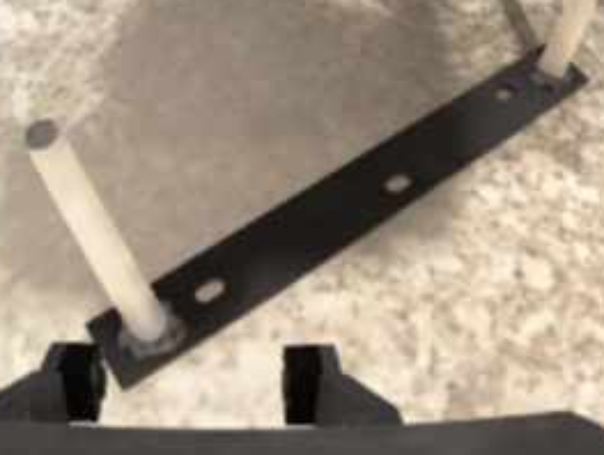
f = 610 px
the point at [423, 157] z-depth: 32.6 centimetres
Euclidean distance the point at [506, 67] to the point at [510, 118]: 4.2 centimetres
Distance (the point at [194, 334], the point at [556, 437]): 18.7 centimetres
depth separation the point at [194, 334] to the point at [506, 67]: 8.9 centimetres
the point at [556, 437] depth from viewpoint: 12.0 centimetres
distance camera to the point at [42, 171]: 15.1 centimetres
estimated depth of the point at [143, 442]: 11.3 centimetres
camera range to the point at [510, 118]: 34.2 centimetres
